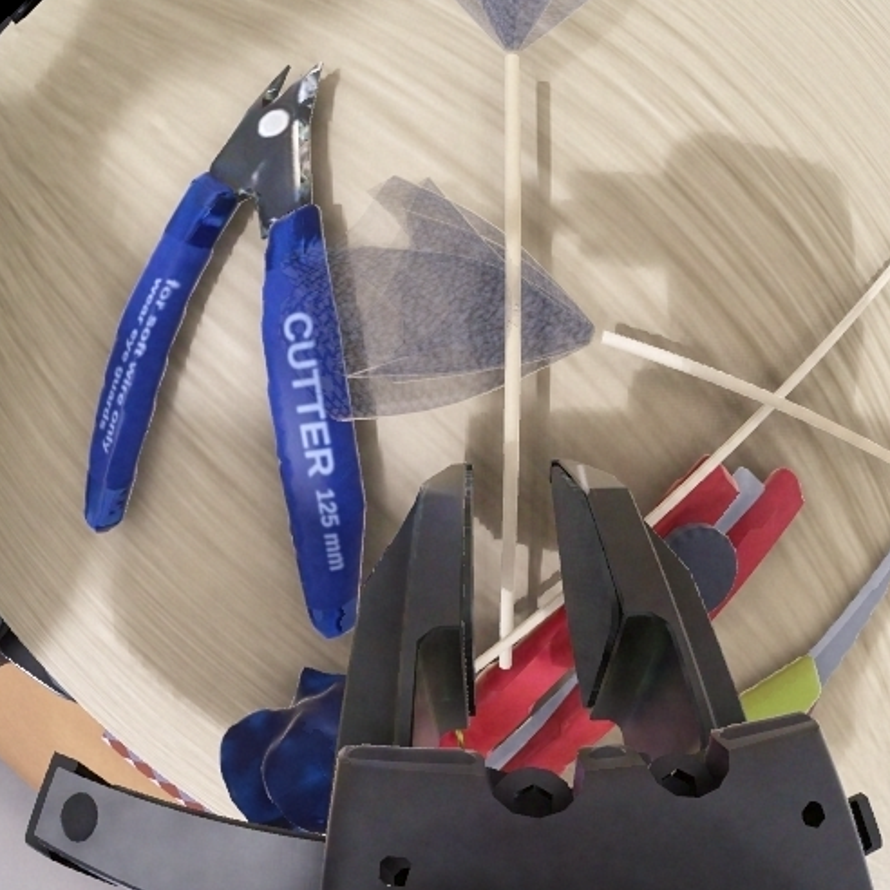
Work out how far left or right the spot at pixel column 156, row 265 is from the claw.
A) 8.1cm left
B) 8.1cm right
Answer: A
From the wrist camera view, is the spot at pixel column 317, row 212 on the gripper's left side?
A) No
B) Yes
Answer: B
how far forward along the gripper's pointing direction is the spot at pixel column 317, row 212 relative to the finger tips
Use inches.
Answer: 0.7in
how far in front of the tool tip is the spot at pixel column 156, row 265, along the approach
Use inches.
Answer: 0.4in
